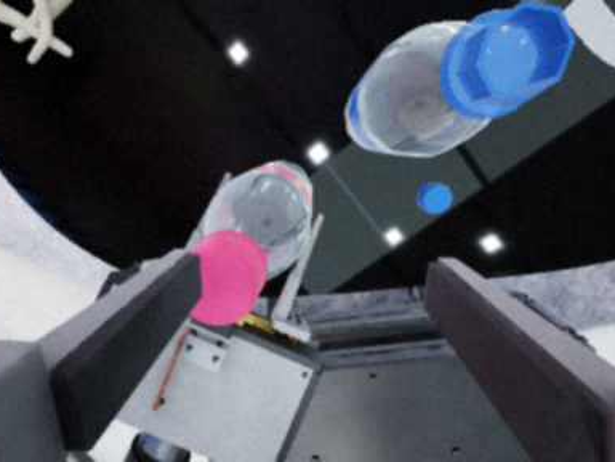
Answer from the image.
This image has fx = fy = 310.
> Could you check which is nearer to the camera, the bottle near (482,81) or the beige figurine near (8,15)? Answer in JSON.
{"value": "bottle"}
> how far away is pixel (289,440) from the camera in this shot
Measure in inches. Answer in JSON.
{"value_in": 7.9}
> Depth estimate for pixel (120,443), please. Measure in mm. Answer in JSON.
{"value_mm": 954}
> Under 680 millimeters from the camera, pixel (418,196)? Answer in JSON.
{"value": true}
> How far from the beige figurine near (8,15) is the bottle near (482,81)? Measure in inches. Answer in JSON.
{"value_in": 15.6}
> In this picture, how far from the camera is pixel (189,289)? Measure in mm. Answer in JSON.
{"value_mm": 72}
